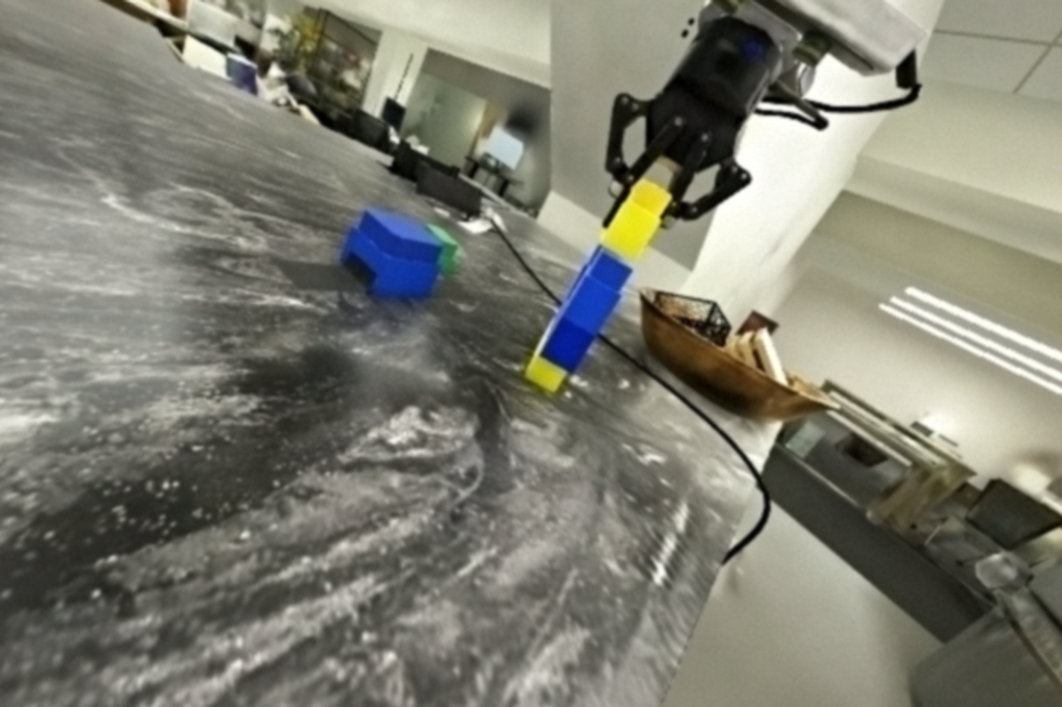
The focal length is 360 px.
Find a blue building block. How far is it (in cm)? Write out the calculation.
Position in the image: (611, 275)
Endpoints: (577, 326), (619, 256)
Size in the image = sqrt((619 - 577)^2 + (326 - 256)^2) = 82 px
Physical size: about 6.2 cm
Depth = focal length * physical size / size in the image = 360 * 6.2 / 82 = 27.2 cm
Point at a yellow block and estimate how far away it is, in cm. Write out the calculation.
Position in the image: (642, 211)
Endpoints: (616, 250), (658, 186)
Size in the image = sqrt((658 - 616)^2 + (250 - 186)^2) = 77 px
Physical size: about 5.8 cm
Depth = focal length * physical size / size in the image = 360 * 5.8 / 77 = 27.1 cm
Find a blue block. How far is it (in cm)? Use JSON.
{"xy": [405, 252], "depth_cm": 32.8}
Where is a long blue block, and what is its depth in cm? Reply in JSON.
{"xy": [560, 353], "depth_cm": 29.3}
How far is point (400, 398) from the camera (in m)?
0.230
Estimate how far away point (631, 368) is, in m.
0.522
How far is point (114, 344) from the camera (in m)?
0.167
